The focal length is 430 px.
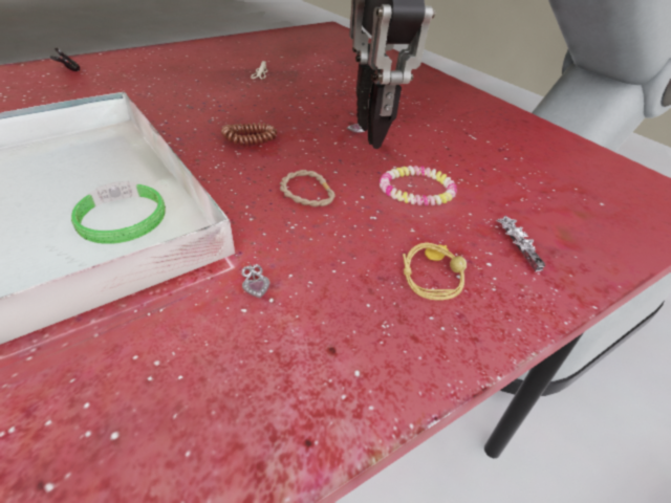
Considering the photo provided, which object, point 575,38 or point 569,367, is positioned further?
point 569,367

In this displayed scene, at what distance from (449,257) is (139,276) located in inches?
9.52

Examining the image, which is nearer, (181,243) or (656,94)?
(181,243)

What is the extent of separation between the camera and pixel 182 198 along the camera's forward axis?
0.415m

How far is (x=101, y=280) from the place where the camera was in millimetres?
300

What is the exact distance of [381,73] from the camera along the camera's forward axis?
1.083 ft

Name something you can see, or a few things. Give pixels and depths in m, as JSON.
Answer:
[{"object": "brown spiral hair tie", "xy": [225, 130], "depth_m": 0.484}, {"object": "silver star hair clip", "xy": [513, 231], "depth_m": 0.380}, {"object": "pink yellow spiral hair tie", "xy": [452, 190], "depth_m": 0.429}, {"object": "brown braided hair tie", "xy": [327, 201], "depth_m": 0.413}, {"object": "green bangle", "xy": [83, 209], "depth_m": 0.381}, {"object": "silver heart jewelry", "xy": [259, 289], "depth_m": 0.324}]

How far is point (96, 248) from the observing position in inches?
13.90

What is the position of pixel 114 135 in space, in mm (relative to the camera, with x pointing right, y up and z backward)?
(-258, 135, -502)

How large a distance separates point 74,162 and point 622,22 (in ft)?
2.498

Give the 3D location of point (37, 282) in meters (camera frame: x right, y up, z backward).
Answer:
(-0.224, -0.023, -0.323)

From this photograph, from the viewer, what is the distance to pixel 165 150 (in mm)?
438

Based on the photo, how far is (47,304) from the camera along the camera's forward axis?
28.7cm

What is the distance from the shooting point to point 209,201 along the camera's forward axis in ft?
1.195

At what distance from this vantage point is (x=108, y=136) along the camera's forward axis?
500 mm

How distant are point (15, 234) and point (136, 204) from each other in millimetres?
98

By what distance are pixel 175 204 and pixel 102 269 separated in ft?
0.413
